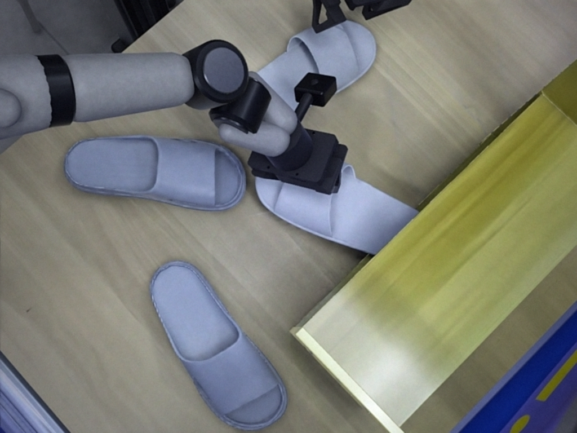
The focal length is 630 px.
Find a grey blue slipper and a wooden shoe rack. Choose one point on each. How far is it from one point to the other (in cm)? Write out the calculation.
Grey blue slipper: at (128, 164), depth ≈ 95.0 cm
Wooden shoe rack: at (365, 319), depth ≈ 70.2 cm
Difference across the image ≈ 38.1 cm
Depth difference = 95.0 - 70.2 = 24.8 cm
Distance = √(difference across the image² + depth difference²) = √(38.1² + 24.8²) = 45.5 cm
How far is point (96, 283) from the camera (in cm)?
93.4
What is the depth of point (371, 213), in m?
0.872
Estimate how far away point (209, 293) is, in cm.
90.7
